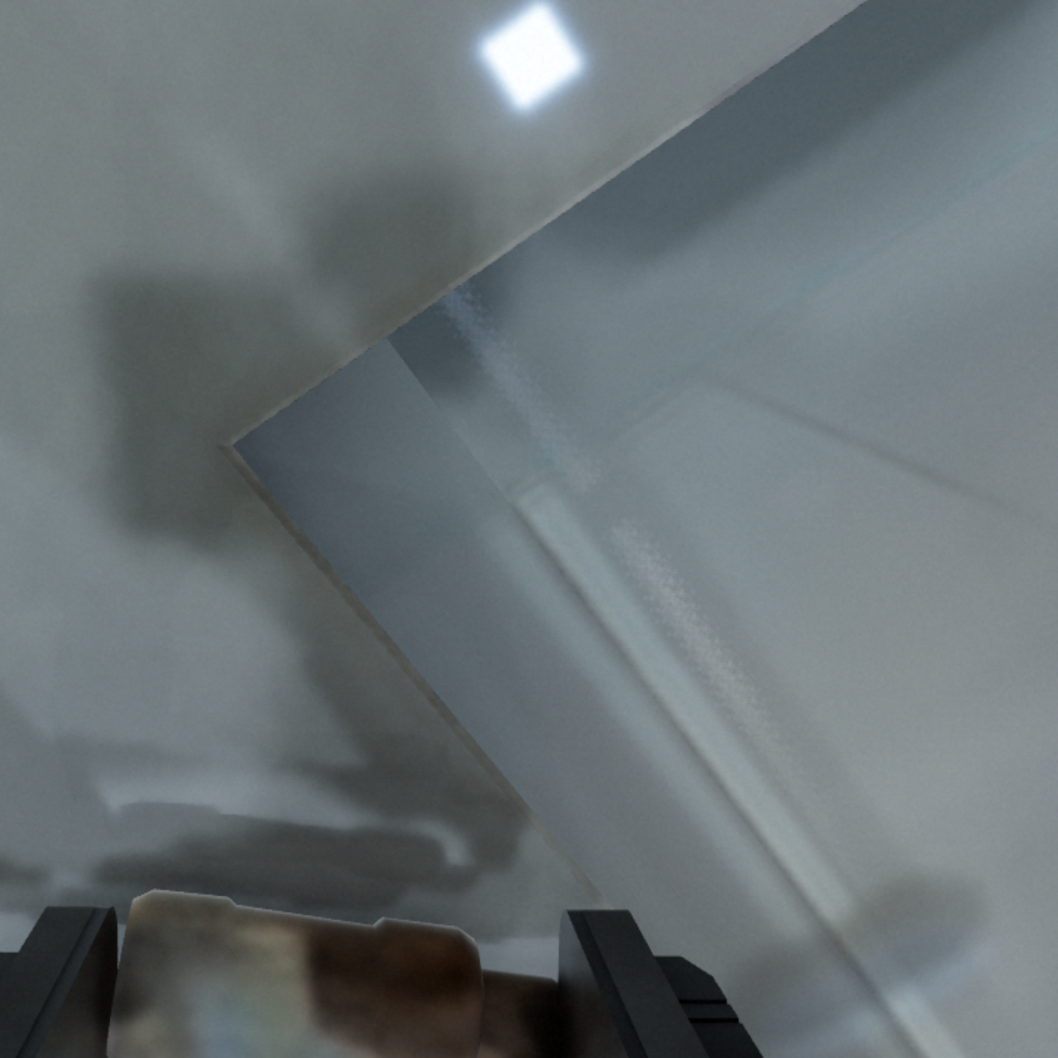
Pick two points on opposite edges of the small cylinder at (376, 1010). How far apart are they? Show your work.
Physical size ≈ 4.7 cm
Endpoints: (117, 977), (562, 1035)
Apparent size = √((562 − 117)² + (1035 − 977)²) = 449 px
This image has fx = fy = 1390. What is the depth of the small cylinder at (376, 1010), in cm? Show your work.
Distance = focal length × physical size ÷ apparent size = 1390 × 4.7 ÷ 449 = 14.6 cm
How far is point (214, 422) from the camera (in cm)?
14.0
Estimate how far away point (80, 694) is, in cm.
15.3
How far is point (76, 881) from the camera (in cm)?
16.4
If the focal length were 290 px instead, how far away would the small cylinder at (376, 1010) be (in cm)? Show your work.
Distance = focal length × physical size ÷ apparent size = 290 × 4.7 ÷ 449 = 3.0 cm
